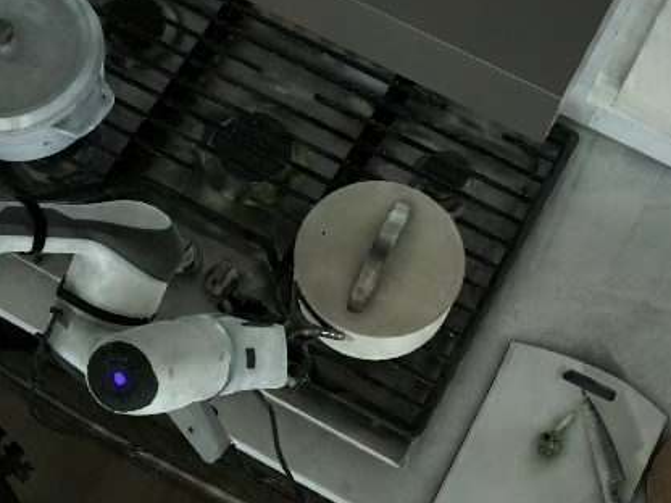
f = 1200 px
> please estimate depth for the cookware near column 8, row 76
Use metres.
1.50 metres
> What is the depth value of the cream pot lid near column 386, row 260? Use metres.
1.42 metres
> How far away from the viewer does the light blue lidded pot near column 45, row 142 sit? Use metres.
1.53 metres
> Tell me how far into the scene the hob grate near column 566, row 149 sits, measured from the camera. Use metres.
1.62 metres
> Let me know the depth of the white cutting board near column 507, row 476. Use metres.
1.48 metres
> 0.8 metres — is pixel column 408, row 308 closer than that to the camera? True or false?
false
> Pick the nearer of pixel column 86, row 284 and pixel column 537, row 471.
pixel column 86, row 284
